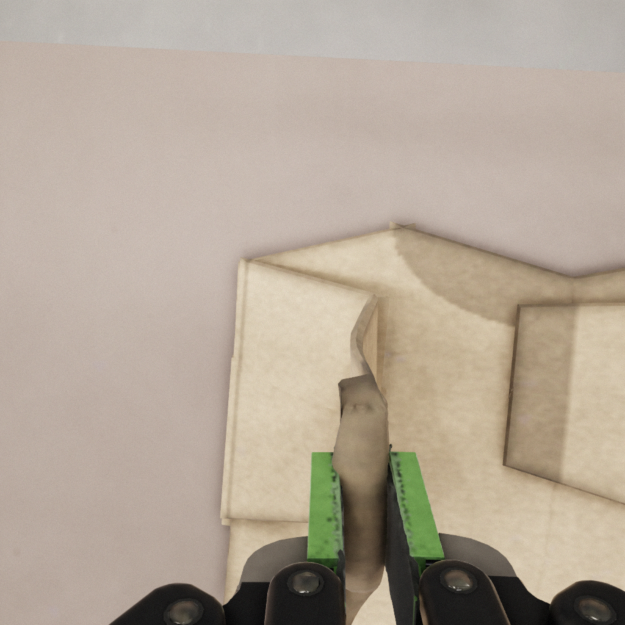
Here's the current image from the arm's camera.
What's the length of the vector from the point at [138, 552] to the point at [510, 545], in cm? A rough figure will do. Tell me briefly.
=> Straight line: 18cm.
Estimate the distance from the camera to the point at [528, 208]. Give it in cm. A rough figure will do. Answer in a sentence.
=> That's 26cm.
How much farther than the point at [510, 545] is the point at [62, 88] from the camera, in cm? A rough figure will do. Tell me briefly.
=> About 4cm further away.
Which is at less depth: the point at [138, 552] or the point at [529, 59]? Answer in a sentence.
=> The point at [138, 552] is in front.
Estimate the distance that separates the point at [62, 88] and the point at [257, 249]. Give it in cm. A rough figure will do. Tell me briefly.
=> Roughly 13cm.
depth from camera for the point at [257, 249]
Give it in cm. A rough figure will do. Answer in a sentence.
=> The depth is 29cm.
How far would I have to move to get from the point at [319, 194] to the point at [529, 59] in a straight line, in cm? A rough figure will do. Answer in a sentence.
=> That's roughly 94cm.
